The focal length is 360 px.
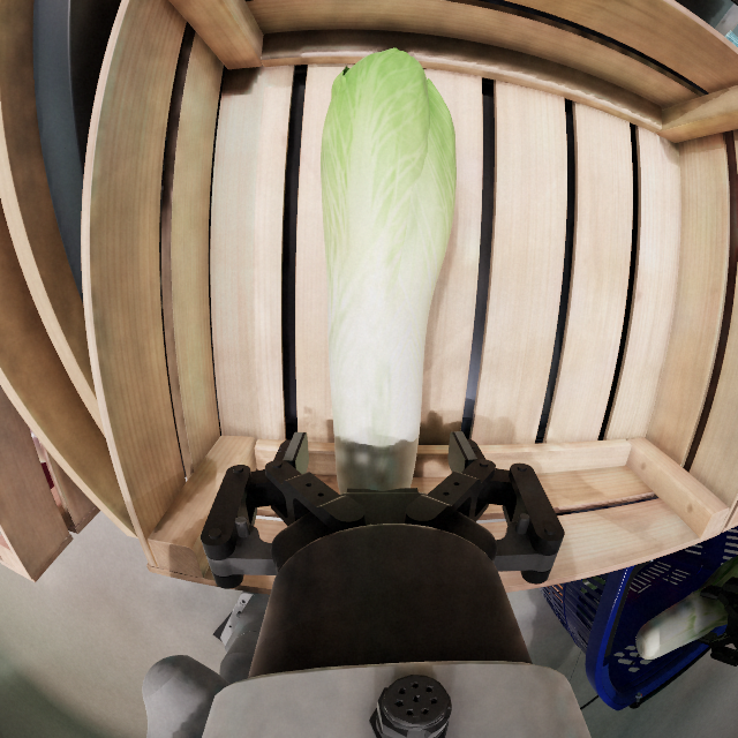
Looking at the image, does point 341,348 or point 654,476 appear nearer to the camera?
point 341,348

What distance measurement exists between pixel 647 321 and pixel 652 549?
20.4 centimetres

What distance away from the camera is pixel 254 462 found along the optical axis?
0.29 m

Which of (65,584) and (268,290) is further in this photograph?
(65,584)

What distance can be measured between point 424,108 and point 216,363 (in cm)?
24.0

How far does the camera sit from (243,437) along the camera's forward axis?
292 millimetres

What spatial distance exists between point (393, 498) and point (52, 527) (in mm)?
292

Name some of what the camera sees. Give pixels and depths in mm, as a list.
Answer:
- cabbage (390, 143): 168 mm

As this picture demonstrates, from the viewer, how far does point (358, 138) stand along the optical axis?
0.17 meters

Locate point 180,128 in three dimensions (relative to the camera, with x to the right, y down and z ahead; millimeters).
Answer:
(-118, -150, 172)

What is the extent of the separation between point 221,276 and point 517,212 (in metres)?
0.23

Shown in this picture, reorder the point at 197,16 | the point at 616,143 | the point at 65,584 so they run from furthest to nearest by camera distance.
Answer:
the point at 65,584 → the point at 616,143 → the point at 197,16

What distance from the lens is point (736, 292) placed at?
0.605ft

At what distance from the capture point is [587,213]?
0.25 m

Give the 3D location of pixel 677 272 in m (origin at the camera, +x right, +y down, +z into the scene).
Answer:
(0.301, -0.094, 0.257)

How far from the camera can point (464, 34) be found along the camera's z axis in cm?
18.3

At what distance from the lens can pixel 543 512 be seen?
128mm

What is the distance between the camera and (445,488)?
0.14 m
